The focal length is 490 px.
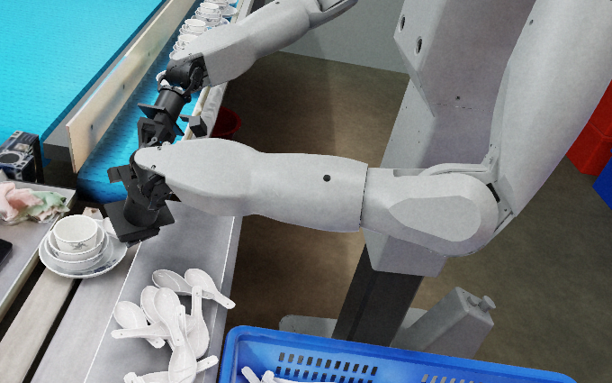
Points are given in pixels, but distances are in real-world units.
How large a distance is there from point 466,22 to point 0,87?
1257 millimetres

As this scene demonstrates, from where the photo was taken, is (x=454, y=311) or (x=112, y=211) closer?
(x=112, y=211)

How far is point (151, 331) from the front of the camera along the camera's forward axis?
0.730 metres

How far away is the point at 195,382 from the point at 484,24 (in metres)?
0.695

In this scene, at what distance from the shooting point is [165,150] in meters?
0.699

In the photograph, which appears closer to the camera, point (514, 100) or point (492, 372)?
point (514, 100)

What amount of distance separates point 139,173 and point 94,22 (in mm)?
1454

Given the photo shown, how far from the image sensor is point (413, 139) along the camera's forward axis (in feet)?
3.187

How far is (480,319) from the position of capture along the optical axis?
129.4 centimetres

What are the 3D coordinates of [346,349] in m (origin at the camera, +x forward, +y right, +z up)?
(0.820, 0.064, -0.258)

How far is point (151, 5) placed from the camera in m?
2.184

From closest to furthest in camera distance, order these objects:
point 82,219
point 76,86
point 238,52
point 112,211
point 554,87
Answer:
point 554,87
point 112,211
point 82,219
point 238,52
point 76,86

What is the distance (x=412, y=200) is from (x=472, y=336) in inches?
33.38

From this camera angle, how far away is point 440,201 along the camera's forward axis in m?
0.625

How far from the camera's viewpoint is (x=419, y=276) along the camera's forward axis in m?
1.163

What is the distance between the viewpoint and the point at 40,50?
1.602 metres

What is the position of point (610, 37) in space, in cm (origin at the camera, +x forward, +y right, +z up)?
(57.3, 33.5, 17.0)
